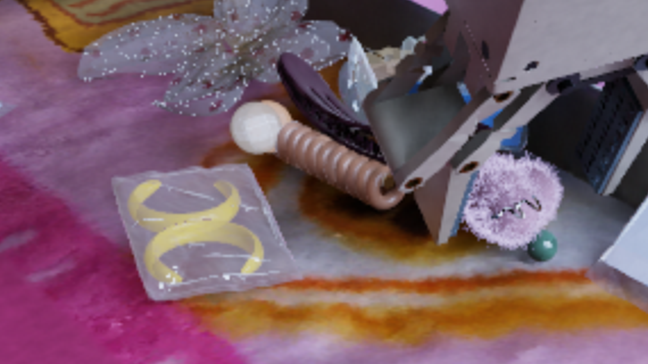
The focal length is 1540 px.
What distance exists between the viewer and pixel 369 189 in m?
0.56

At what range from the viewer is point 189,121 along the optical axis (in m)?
0.64

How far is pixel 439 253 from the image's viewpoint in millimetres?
543

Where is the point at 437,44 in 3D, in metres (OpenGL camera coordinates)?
(0.033, 0.040, -0.452)

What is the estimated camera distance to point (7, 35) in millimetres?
724

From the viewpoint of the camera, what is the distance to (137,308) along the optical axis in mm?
514

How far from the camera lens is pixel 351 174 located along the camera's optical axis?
57.1cm

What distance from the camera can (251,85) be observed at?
673 millimetres

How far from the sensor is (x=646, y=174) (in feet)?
1.83

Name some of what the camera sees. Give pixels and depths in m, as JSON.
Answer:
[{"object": "pink pompom", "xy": [508, 199], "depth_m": 0.519}, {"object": "yellow hoop earrings", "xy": [169, 219], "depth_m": 0.541}, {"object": "dark purple hair clip", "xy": [328, 114], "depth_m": 0.593}, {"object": "spiral hair accessory", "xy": [303, 151], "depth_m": 0.590}]

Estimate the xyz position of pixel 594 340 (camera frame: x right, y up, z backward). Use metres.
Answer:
(0.087, -0.051, -0.490)
